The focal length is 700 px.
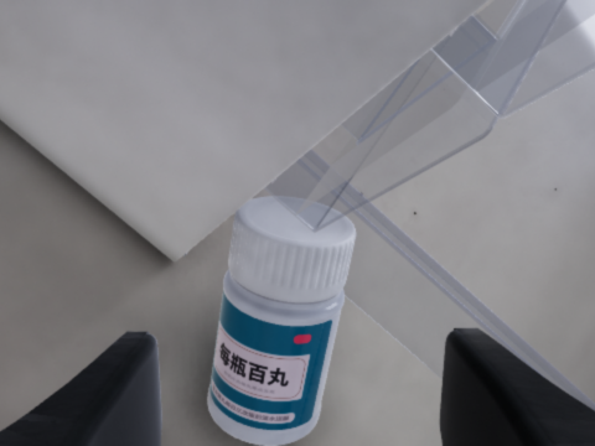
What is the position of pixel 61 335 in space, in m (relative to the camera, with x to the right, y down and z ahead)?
(-0.075, 0.036, 0.223)

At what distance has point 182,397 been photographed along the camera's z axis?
0.234m

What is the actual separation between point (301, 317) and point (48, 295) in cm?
8.6

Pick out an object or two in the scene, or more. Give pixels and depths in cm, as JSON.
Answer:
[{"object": "white bottle", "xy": [270, 369], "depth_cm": 20.3}]

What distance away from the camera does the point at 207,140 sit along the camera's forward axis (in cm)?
17.8

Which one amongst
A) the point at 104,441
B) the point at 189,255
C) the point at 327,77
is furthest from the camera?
the point at 189,255

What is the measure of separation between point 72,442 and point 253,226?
4.57 inches

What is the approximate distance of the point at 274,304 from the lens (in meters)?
0.196

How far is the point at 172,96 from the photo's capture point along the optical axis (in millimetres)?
171

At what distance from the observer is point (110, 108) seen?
191 millimetres

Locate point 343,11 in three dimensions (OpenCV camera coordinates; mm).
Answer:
(8, -38, 124)

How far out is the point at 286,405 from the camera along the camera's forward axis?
8.24 inches

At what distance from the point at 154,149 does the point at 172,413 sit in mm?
91

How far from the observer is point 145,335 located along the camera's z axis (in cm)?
11.8

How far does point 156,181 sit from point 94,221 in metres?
0.042

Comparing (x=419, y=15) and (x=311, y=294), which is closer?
(x=419, y=15)

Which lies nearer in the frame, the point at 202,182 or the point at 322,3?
the point at 322,3

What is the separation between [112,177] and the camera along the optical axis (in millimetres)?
222
